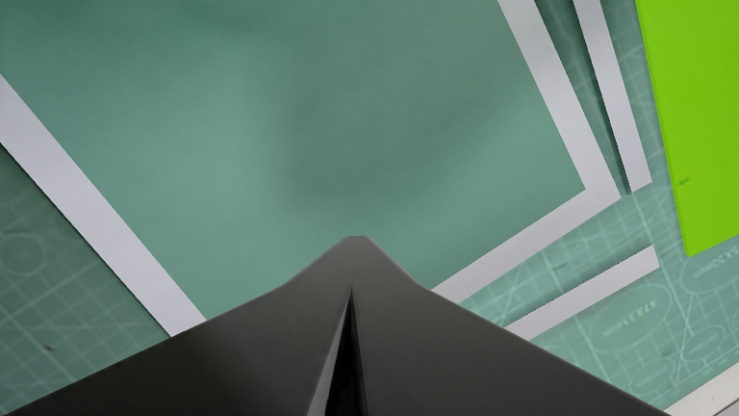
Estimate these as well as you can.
As far as I can tell, the white strip seen at (590, 293) is 335 millimetres from the camera.
The depth at point (524, 8) is 278 millimetres.
Point (726, 382) sits 383 millimetres from the camera.
The depth of point (470, 181) is 299 millimetres.
Relative to point (110, 20), point (656, 354) is further back by 117 millimetres.
The distance of point (208, 99) from the white strip seen at (590, 293) is about 199 millimetres.
